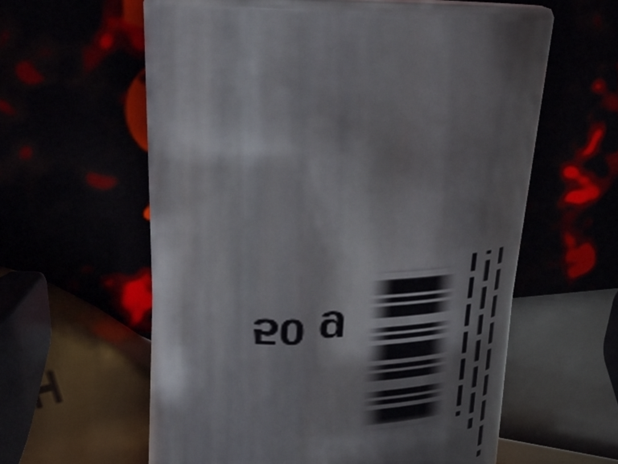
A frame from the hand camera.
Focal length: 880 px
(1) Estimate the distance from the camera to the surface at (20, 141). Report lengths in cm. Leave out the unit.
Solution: 13.4
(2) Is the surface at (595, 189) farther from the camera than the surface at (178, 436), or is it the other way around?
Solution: surface at (595, 189)
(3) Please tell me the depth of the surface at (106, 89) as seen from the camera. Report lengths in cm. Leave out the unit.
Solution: 13.5
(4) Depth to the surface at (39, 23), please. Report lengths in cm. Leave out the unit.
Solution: 12.8
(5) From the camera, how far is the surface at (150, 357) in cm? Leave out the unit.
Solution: 14.9
